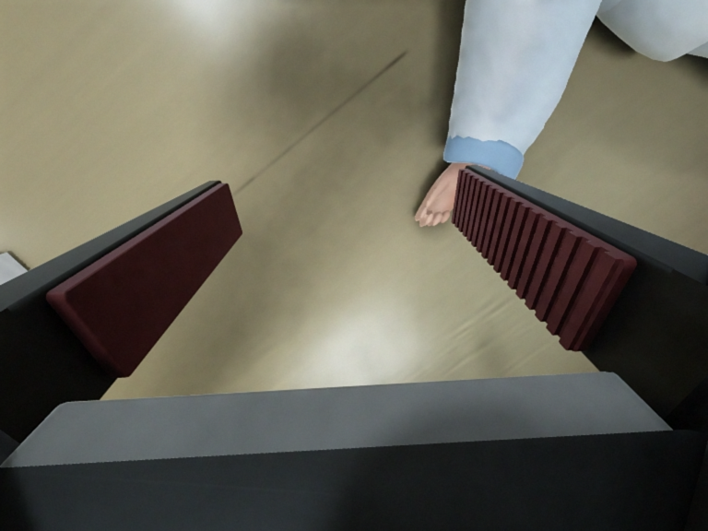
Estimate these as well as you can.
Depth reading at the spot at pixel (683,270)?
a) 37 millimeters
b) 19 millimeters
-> a)
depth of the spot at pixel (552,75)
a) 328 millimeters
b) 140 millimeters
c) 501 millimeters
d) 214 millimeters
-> b)
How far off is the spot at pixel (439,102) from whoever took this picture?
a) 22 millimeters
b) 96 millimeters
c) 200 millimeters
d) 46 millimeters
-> c)
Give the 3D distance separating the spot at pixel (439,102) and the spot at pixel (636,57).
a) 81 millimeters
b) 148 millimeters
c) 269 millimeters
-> b)
